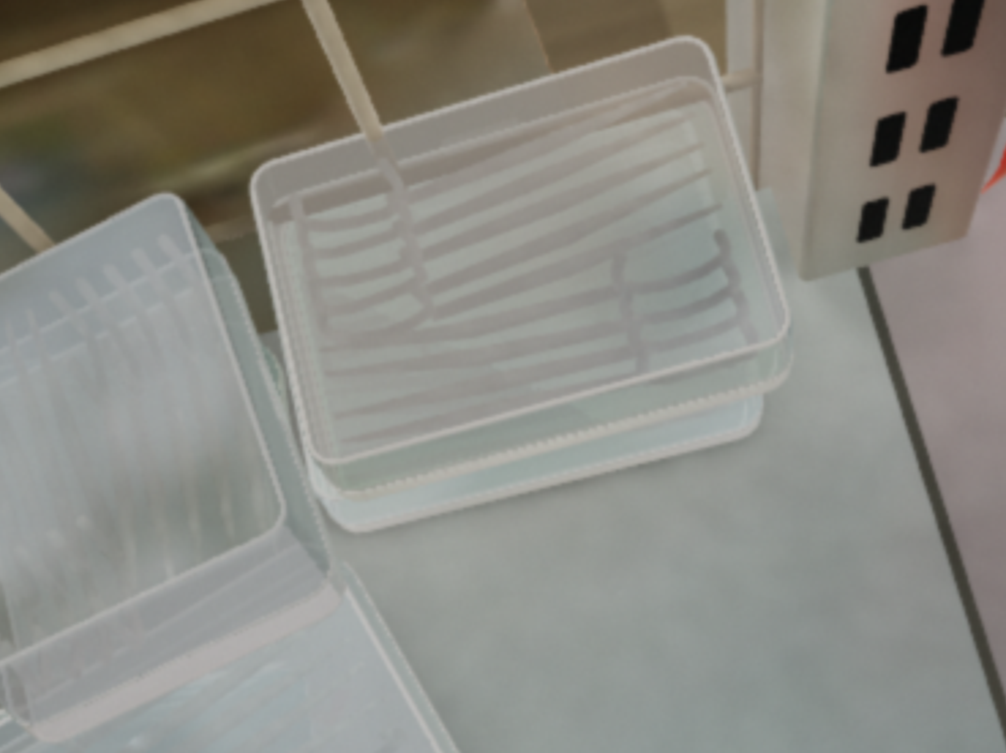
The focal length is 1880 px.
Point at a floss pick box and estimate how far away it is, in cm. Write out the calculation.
Location: (470, 296)
Opposite edges: (283, 346), (757, 203)
Apparent size = √((757 − 283)² + (346 − 203)²) = 495 px
Actual size ≈ 7.9 cm
Depth = focal length × actual size ÷ apparent size = 1880 × 7.9 ÷ 495 = 30.0 cm
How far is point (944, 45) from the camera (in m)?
0.263
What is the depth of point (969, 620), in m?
0.327
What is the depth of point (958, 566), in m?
0.330
